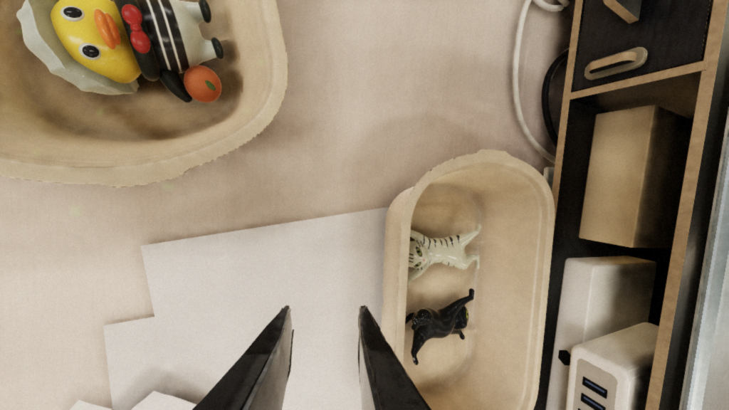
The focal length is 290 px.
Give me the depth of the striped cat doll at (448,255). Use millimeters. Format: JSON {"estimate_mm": 191}
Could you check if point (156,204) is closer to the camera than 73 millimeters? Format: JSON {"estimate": false}
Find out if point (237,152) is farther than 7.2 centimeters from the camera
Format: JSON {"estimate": true}
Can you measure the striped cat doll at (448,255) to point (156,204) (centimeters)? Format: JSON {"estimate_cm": 16.7}
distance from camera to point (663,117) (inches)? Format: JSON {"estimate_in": 7.1}
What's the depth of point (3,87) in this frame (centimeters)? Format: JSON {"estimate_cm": 10.8}
